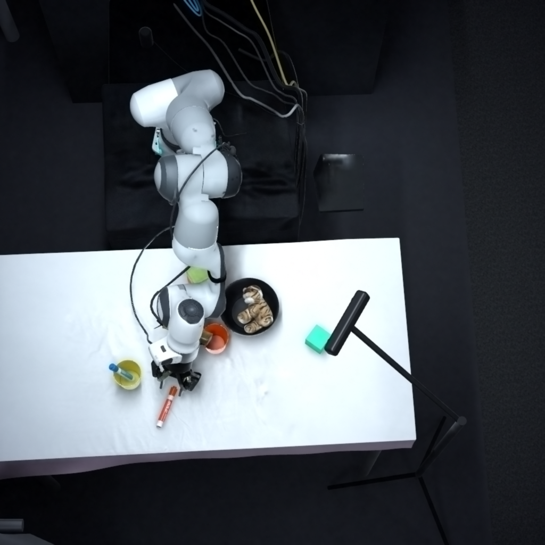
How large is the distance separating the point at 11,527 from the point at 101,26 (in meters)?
2.604

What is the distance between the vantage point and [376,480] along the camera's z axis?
421.5 centimetres

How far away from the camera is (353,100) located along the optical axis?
15.866 feet

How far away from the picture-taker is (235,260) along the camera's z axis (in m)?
3.602

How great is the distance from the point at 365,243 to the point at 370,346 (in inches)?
25.36

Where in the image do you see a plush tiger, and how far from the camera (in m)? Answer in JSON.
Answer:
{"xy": [258, 307], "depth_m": 3.483}

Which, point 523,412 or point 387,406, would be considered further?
point 523,412

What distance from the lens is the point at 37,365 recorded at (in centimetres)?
350.1

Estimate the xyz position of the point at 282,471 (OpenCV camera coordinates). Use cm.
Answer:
(3.7, 70.2, 439.6)

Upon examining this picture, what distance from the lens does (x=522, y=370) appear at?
451.8 cm

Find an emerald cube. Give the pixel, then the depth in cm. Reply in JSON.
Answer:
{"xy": [317, 337], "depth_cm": 347.9}

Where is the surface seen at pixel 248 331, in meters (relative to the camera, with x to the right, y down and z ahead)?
(-0.068, 0.167, 3.500)

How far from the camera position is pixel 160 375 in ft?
11.204

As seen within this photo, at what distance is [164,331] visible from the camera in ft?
11.600

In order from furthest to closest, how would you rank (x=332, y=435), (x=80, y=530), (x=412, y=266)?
(x=412, y=266) → (x=80, y=530) → (x=332, y=435)

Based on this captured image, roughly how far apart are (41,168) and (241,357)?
1.587 m

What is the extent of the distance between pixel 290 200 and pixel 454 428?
81.9 cm

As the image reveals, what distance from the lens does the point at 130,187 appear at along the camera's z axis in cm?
357.9

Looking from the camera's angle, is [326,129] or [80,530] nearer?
[80,530]
